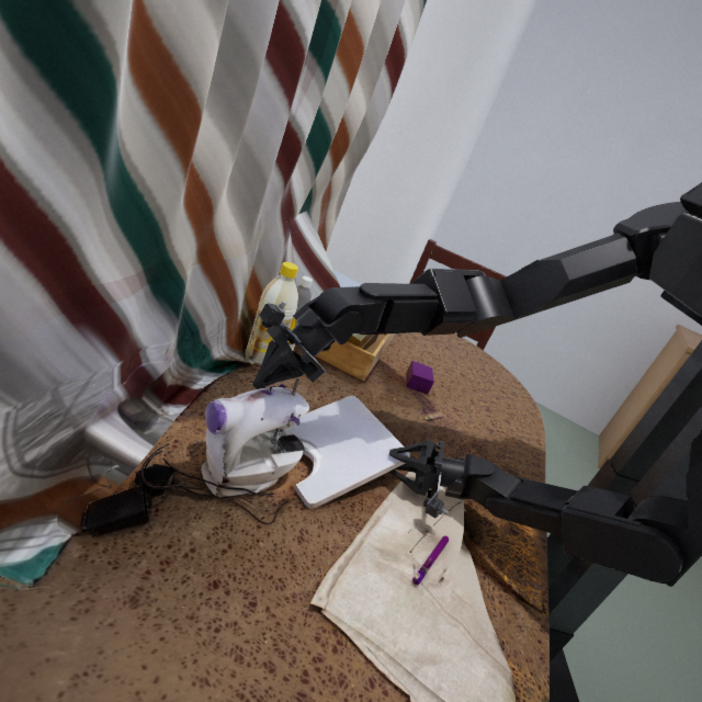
[request] Can you tell me which is farther away, the white mini sewing machine located at [260, 415] or pixel [248, 361]? Answer in JSON.
[reply] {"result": "pixel [248, 361]"}
[request] What's the z-distance of the white extension table located at [348, 432] from the camera (meters)? Answer in JSON.
[reply] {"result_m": 1.052}
[request] what is distance of the black box located at [122, 516] to the camera
Answer in meters. Answer in JSON.
[reply] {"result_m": 0.746}
[request] Depth reading at pixel [406, 433] (meters)? Answer in JSON.
[reply] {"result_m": 1.212}
[request] Measure how far the white mini sewing machine located at [260, 415] and the white extension table located at [348, 432] are from each other. Answer in meters. Answer in JSON.
[reply] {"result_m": 0.285}
[request] Estimate the camera's range to pixel [629, 224]. Answer in meters. Answer in JSON.
[reply] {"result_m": 0.942}
[request] Range to pixel [627, 525] (meters)? Answer in JSON.
[reply] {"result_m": 0.758}
